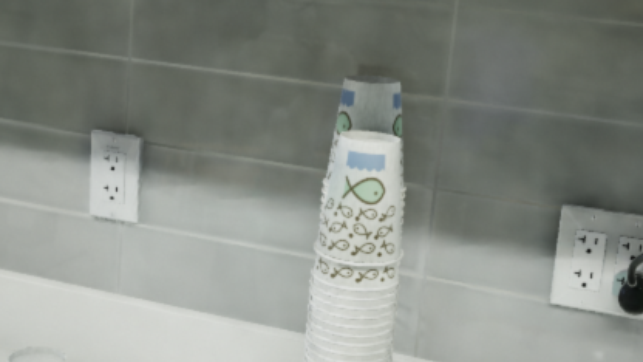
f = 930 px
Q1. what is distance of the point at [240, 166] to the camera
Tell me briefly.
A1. Roughly 113.4 cm.

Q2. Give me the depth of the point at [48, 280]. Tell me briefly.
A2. It's 125.6 cm away.

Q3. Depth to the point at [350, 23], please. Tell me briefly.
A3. That's 105.4 cm.

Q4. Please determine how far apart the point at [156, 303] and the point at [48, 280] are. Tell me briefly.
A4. About 16.3 cm apart.

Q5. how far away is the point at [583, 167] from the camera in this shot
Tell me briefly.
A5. About 99.7 cm from the camera.

